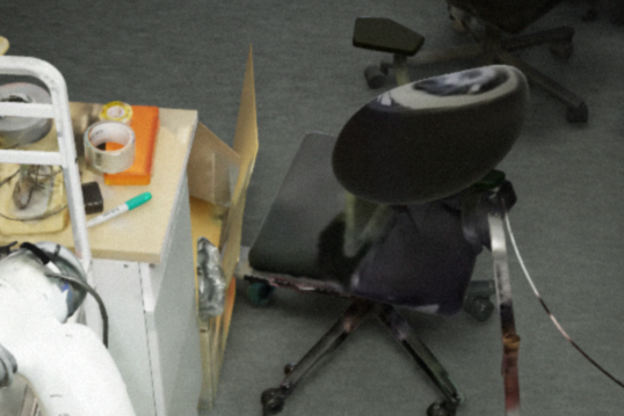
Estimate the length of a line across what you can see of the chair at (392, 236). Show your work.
True size ≈ 48.4 cm
Edges: (272, 200), (475, 262)
Apparent size = √((475 - 272)² + (262 - 200)²) = 212 px
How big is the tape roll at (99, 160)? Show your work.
True size ≈ 9.2 cm
Edges: (84, 146), (135, 146)
Apparent size = 135 - 84 = 51 px
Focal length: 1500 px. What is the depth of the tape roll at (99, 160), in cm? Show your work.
Distance from the camera = focal length × true size / apparent size = 1500 × 9.2 / 51 = 270.6 cm
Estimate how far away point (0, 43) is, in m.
2.612
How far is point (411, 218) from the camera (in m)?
3.279
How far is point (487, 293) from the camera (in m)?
3.755
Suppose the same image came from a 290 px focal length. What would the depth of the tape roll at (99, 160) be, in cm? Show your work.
Distance from the camera = focal length × true size / apparent size = 290 × 9.2 / 51 = 52.3 cm
